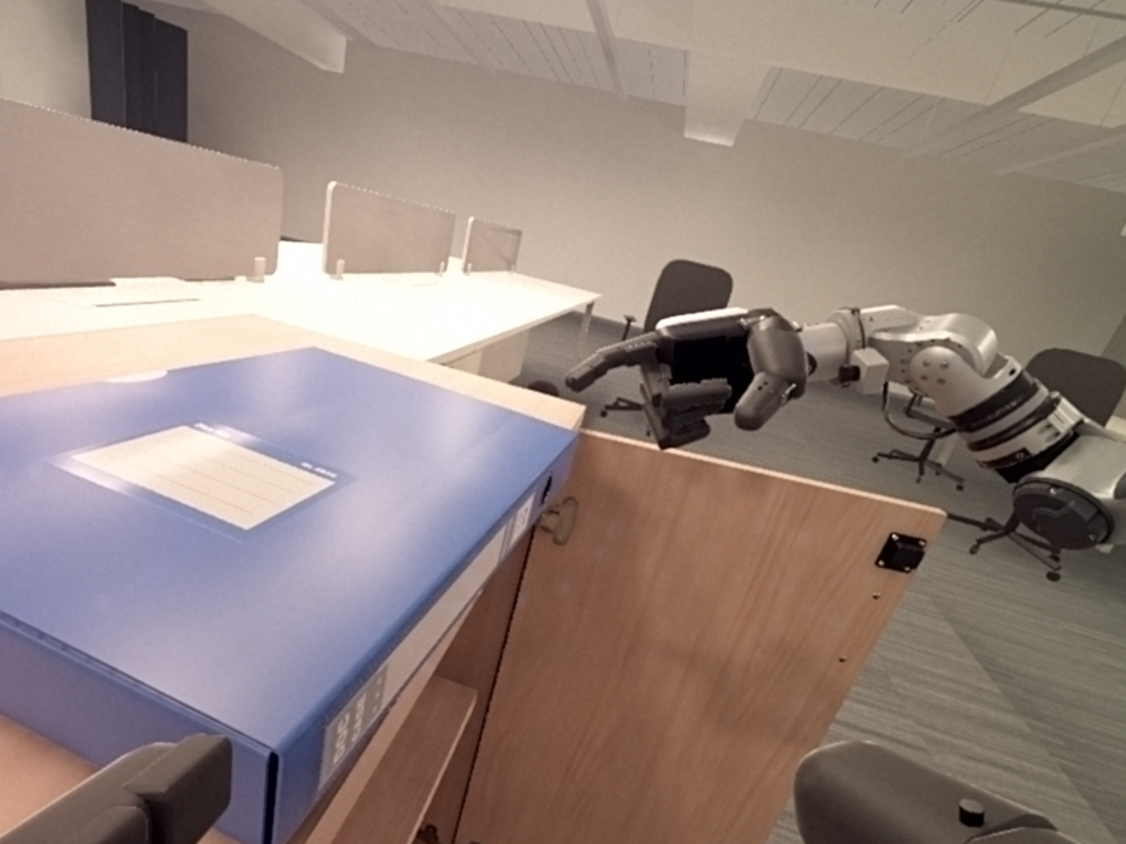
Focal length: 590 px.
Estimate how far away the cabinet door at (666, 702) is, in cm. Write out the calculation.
Real size ≈ 44.5 cm
Endpoints: (501, 659), (821, 742)
Size in pixels = √((821 − 501)² + (742 − 659)²) = 331 px
Depth = focal length × real size / size in pixels = 590 × 44.5 / 331 = 79.3 cm
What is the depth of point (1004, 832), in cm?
7.2
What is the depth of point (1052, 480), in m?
0.430
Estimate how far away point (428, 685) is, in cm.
78.2
